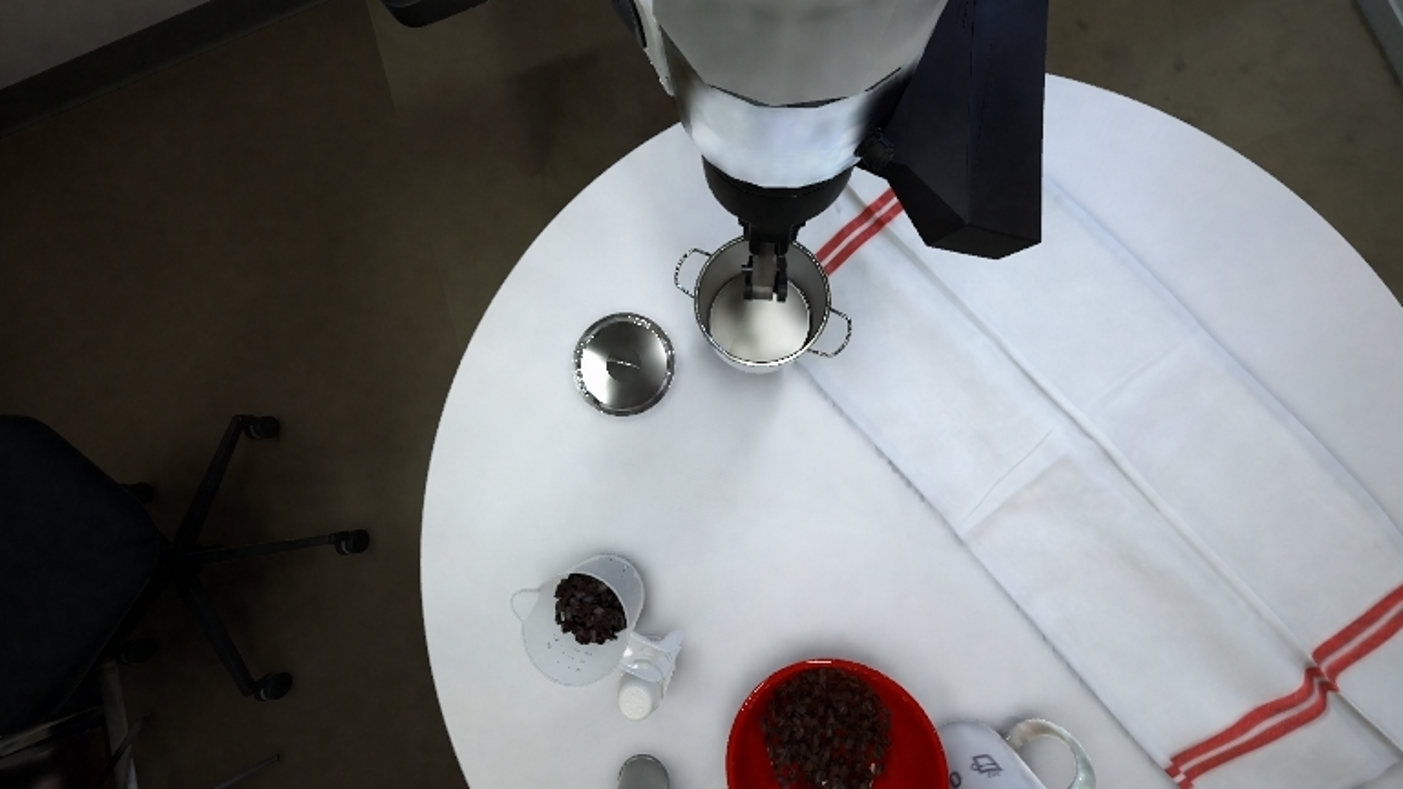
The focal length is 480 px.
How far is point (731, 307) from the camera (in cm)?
40.4
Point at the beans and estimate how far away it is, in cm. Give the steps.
Location: (791, 720)
Opposite edges: (762, 727), (891, 727)
Size in the image = 891 − 762 = 129 px
Actual size ≈ 10.5 cm
Distance = focal length × actual size / size in the image = 480 × 10.5 / 129 = 39.1 cm
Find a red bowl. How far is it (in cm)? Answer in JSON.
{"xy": [908, 733], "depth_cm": 37.7}
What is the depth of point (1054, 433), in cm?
40.2
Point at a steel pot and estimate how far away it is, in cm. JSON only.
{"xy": [753, 331], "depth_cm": 40.0}
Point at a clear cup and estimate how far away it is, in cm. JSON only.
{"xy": [656, 656], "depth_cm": 36.5}
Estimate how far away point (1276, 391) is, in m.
0.402
